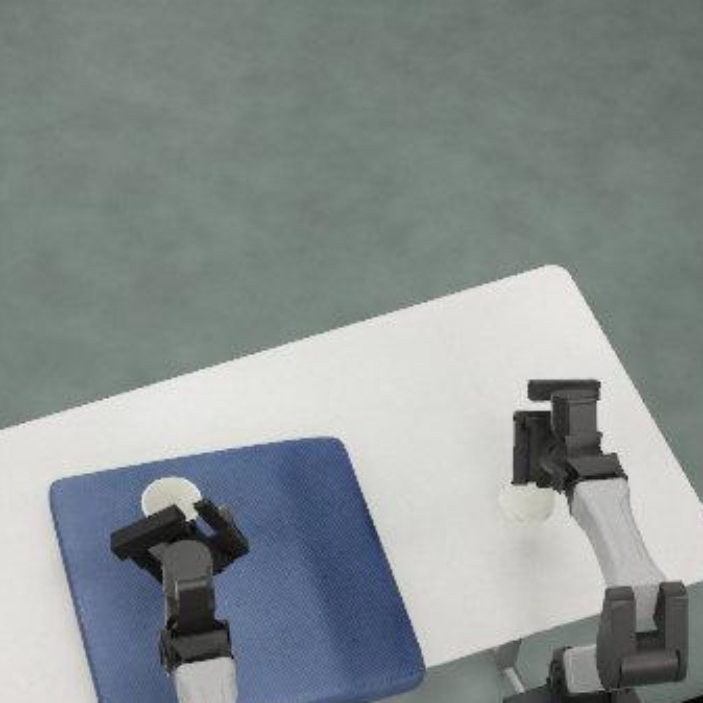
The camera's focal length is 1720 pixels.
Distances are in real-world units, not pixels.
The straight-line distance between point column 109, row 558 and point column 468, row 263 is 1.7m.
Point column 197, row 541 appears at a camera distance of 2.1m.
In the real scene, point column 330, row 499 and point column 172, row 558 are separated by 0.5m, point to point.
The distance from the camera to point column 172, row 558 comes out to 2.0m.
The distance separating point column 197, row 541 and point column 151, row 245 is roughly 1.8m.
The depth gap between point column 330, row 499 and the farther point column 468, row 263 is 1.4m.
